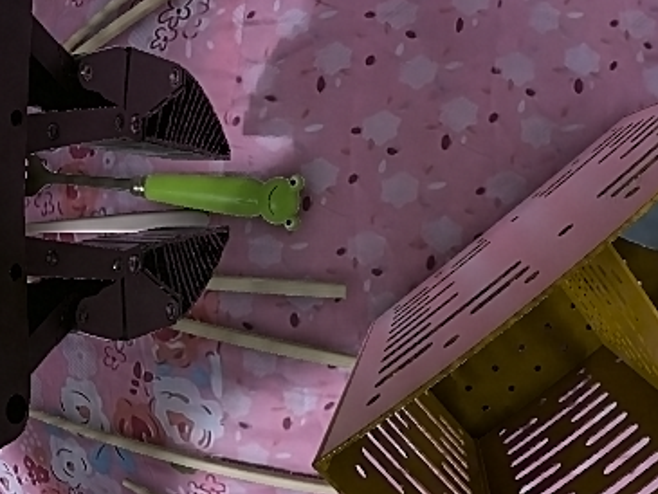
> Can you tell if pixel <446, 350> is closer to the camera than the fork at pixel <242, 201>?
yes
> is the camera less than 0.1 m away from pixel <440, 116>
no
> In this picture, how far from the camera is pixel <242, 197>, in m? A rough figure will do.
~0.22 m
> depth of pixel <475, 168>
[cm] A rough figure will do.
~22 cm
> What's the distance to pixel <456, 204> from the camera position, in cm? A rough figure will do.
~22 cm
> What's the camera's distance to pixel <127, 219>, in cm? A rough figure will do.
~24 cm
